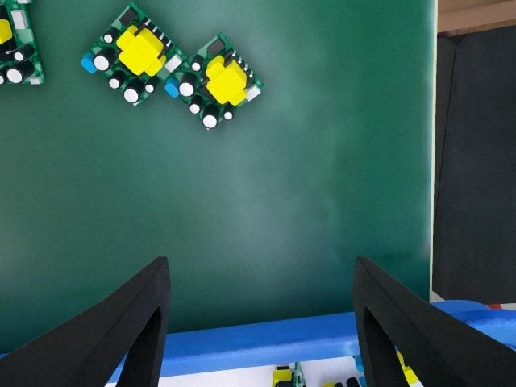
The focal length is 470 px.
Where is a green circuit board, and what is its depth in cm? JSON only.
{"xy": [217, 69], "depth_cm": 20.1}
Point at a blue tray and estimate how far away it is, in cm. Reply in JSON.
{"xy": [180, 355], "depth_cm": 27.2}
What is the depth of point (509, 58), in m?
0.714
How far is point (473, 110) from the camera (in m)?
0.757
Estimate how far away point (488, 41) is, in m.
0.701
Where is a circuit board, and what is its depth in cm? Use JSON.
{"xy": [147, 56], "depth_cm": 19.6}
